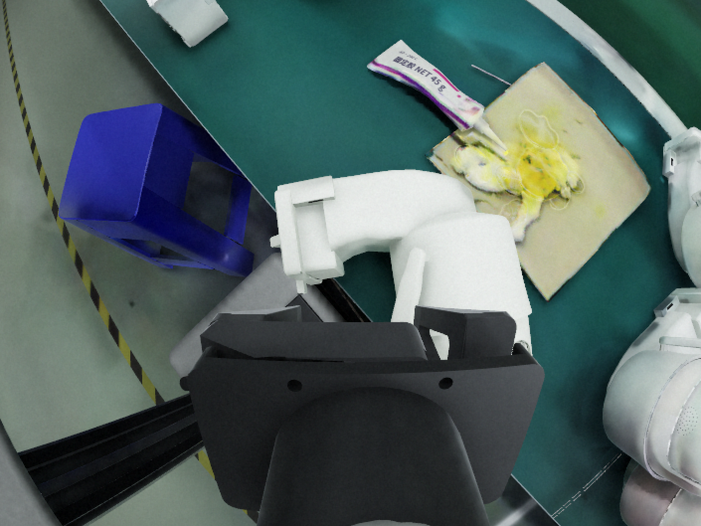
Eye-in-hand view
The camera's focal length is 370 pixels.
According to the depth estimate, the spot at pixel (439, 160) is 32 centimeters from the camera.
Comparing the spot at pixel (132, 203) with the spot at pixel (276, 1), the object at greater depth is the spot at pixel (132, 203).
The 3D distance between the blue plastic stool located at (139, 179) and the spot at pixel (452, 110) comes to 60 centimeters.
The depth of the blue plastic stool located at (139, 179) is 63 centimeters.
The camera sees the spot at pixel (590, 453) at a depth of 28 centimeters.
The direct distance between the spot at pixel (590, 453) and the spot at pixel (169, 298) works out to 122 centimeters.
